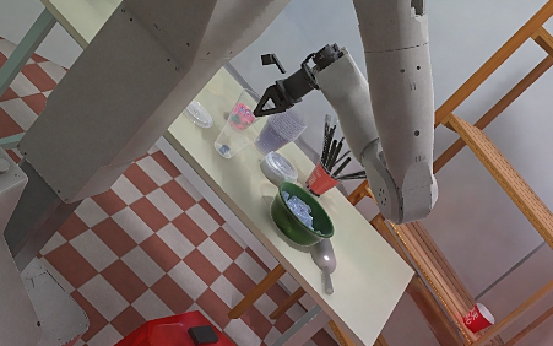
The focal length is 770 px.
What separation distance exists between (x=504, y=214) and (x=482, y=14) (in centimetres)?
75.3

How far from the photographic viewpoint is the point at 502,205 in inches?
114.63

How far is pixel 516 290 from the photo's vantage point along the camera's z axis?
2.828 meters

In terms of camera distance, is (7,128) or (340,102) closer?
(340,102)

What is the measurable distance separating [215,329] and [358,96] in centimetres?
66.0

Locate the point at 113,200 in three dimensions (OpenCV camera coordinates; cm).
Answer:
(-59.7, 10.1, 282.7)

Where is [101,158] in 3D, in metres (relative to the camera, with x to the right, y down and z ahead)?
(-0.342, -0.027, 1.509)

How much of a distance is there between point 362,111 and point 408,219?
26.2 centimetres

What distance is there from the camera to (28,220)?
1.614m

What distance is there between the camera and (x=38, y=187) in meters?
1.591

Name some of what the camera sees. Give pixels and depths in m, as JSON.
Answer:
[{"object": "silver metal ice scoop", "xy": [324, 253], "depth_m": 1.804}, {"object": "clear plastic cup", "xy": [237, 133], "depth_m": 1.821}, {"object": "green bowl", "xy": [292, 230], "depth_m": 1.763}, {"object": "red straw cup", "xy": [323, 182], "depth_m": 2.070}]

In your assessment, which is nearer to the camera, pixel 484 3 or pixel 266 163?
pixel 266 163

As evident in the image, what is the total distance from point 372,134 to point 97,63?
55.1 cm

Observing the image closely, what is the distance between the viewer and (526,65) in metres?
2.800

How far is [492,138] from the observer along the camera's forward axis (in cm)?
287.8

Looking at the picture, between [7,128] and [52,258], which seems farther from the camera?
[7,128]

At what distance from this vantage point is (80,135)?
1517mm

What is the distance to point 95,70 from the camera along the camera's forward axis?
1482 millimetres
